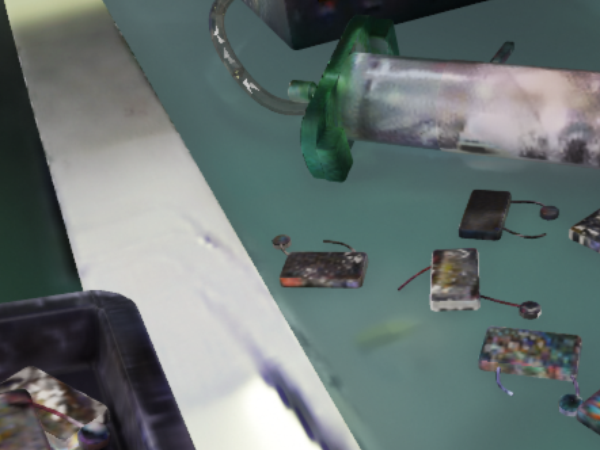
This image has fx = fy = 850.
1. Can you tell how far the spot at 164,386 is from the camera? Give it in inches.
7.9
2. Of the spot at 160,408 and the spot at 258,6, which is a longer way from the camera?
spot at 258,6
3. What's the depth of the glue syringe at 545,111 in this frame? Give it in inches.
13.1
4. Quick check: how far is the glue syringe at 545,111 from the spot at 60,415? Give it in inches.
8.7
